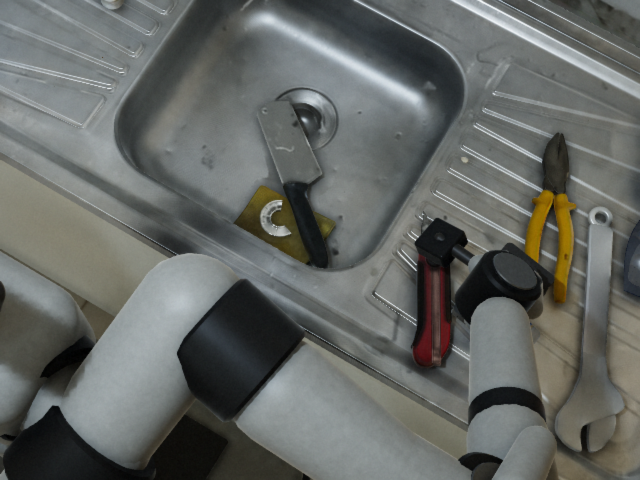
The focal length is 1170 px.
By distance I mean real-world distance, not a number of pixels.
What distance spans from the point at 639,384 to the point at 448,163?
0.34 m

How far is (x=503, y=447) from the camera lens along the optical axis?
906 mm

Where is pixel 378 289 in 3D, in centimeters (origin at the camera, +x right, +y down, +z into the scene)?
(6.9, 5.8, 137.2)

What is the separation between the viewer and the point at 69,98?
1438mm

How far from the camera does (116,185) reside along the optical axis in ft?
4.61

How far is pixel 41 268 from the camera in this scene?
209.7cm

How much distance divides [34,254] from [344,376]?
1.28m

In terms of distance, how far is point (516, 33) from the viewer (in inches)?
58.68

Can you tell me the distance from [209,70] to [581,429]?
673 mm

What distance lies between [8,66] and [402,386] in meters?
0.63

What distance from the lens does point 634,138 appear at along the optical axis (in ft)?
4.75

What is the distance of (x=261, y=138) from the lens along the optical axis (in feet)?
5.07

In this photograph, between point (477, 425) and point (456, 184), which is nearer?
point (477, 425)

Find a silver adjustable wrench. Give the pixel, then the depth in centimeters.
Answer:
[602, 401], 132.1 centimeters

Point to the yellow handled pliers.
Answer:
[552, 161]

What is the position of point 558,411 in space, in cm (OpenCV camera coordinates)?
(27.2, 19.6, 133.3)

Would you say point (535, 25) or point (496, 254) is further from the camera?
point (535, 25)

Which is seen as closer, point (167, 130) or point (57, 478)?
point (57, 478)

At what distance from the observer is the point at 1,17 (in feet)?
4.82

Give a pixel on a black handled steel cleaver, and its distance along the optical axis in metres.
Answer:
(286,149), 1.530 metres
